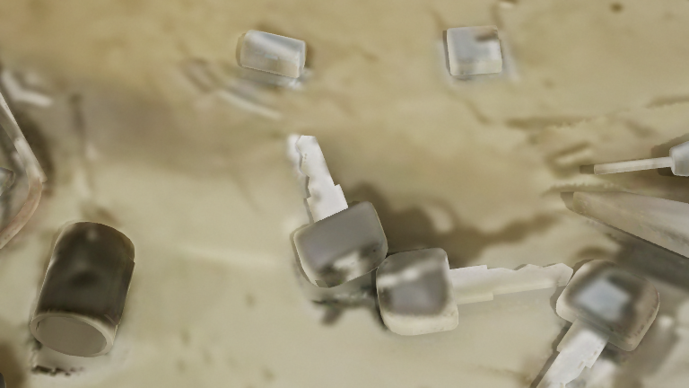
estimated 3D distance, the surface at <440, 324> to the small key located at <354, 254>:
0.024 meters
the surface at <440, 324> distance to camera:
0.355 meters
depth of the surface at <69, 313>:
0.345 meters
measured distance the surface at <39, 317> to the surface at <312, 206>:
0.065 meters
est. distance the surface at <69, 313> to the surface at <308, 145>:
0.071 meters
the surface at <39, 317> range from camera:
0.348 meters
